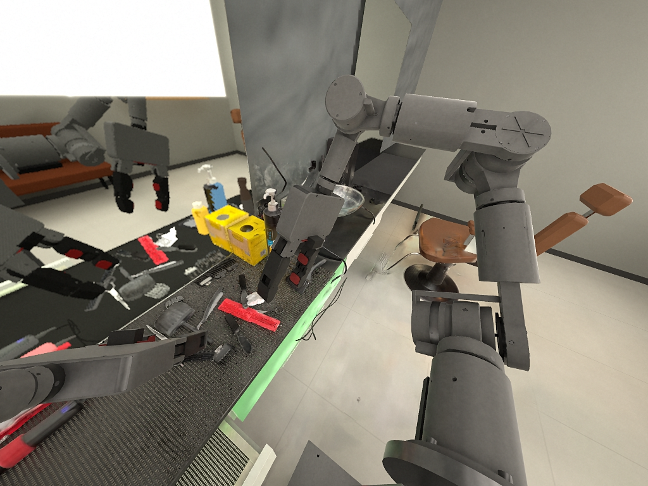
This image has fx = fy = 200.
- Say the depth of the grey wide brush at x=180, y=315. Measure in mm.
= 582
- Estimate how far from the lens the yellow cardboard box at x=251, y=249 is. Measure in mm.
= 739
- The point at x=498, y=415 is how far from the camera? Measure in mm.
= 219
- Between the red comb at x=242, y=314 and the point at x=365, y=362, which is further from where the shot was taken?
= point at x=365, y=362
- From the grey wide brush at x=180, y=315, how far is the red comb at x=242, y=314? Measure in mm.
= 169
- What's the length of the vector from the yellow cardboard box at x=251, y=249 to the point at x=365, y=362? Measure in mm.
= 1298
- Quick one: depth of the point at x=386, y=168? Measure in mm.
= 1908
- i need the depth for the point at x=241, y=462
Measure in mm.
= 486
